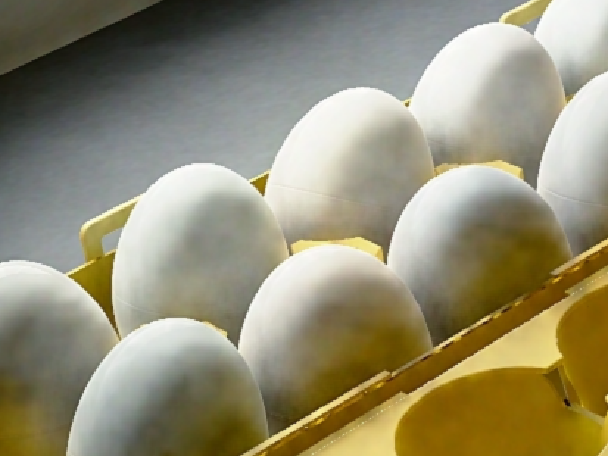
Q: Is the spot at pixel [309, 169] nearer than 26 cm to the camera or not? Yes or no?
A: No
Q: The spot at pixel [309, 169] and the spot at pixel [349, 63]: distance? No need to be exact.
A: About 16 cm
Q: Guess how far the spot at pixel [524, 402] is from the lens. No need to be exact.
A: About 42 cm
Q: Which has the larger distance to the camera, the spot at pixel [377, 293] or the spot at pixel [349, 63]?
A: The spot at pixel [349, 63]
